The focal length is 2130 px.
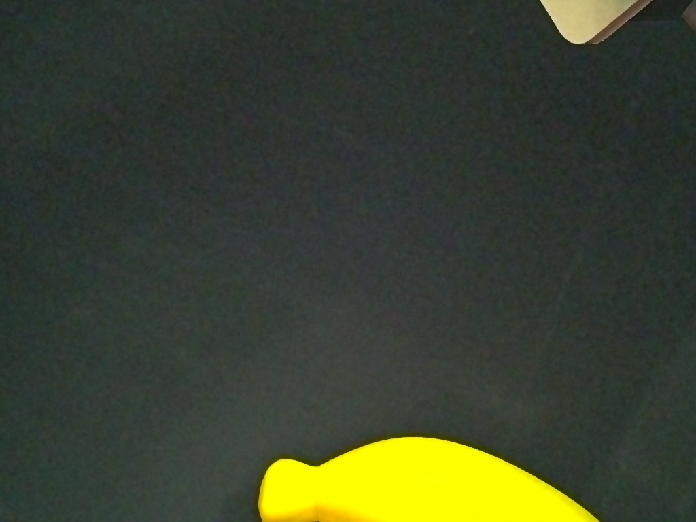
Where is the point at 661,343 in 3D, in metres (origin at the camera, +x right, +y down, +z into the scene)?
(0.075, 0.020, 0.512)

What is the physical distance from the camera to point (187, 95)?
55.0 centimetres

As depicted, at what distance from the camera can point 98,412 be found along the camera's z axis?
1.591ft

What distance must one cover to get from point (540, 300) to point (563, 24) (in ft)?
0.72

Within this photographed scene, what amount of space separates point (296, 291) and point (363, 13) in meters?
0.10

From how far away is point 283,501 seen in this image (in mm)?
454

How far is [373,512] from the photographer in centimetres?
44.7

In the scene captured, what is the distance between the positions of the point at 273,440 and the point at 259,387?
0.050ft

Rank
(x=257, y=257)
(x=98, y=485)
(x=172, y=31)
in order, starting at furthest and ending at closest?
1. (x=172, y=31)
2. (x=257, y=257)
3. (x=98, y=485)

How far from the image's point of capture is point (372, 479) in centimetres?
44.9

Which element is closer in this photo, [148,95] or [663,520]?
[663,520]

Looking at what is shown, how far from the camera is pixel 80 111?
543 mm

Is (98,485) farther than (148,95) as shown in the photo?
No

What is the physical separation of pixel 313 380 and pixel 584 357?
0.07 metres

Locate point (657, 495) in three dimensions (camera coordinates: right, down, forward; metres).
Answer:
(0.070, 0.053, 0.484)

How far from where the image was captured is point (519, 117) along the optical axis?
555 millimetres

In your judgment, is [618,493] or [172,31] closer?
[618,493]

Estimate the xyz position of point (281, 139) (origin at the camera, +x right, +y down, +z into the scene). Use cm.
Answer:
(-1.7, -3.1, 54.3)

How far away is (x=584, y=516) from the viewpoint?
441 mm

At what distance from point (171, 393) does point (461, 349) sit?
0.07 meters

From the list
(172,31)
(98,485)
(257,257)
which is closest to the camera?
(98,485)

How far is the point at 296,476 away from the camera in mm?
457

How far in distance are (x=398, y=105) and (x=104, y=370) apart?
0.11 m
